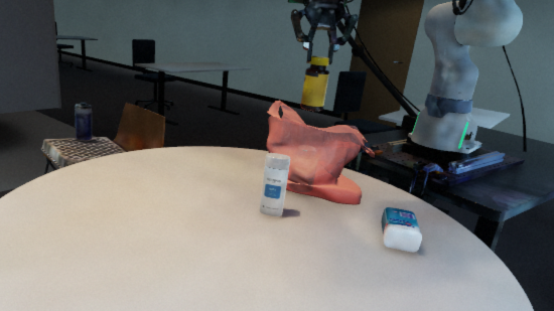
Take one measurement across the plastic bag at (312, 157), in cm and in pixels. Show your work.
True size ≈ 14.8 cm
Edges: (302, 194), (322, 127)
Size in the image = √((322 - 302)² + (194 - 127)²) = 70 px
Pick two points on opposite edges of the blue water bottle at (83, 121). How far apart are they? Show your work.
True size ≈ 17.7 cm
Edges: (83, 102), (83, 139)
Size in the image = 139 - 102 = 37 px
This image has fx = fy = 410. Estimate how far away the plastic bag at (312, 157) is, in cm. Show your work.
Distance = focal length × true size / size in the image = 410 × 14.8 / 70 = 86.7 cm
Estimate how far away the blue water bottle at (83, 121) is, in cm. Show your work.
Distance = focal length × true size / size in the image = 410 × 17.7 / 37 = 196.1 cm
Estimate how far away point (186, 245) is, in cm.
66.0
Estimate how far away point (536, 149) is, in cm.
148.0
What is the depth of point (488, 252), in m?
0.73
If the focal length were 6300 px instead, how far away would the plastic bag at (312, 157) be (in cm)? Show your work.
Distance = focal length × true size / size in the image = 6300 × 14.8 / 70 = 1332.0 cm
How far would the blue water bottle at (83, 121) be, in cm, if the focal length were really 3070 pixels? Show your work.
Distance = focal length × true size / size in the image = 3070 × 17.7 / 37 = 1468.6 cm
